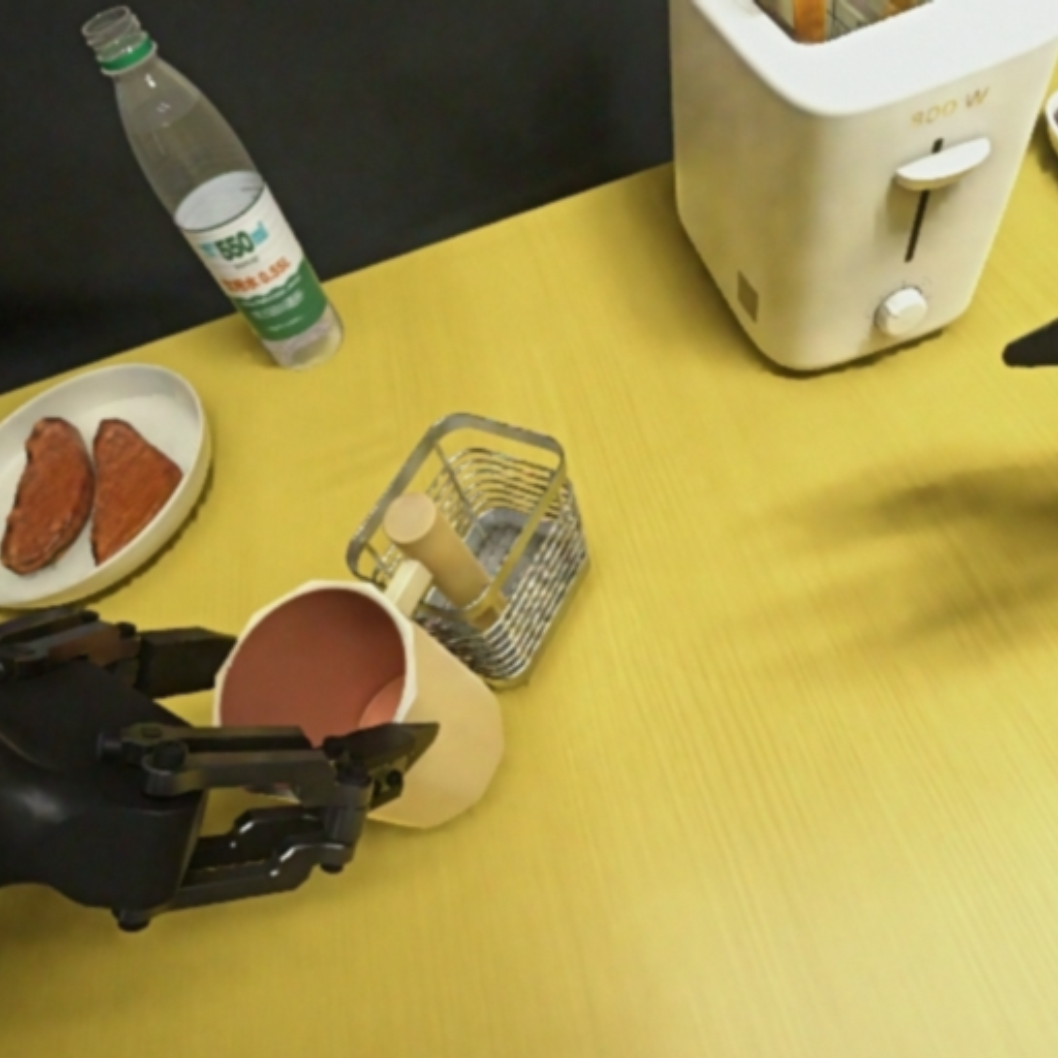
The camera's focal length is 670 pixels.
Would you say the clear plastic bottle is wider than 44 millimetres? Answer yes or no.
yes
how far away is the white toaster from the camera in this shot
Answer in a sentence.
It's about 321 millimetres away.
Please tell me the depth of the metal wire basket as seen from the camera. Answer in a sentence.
Its depth is about 335 millimetres.
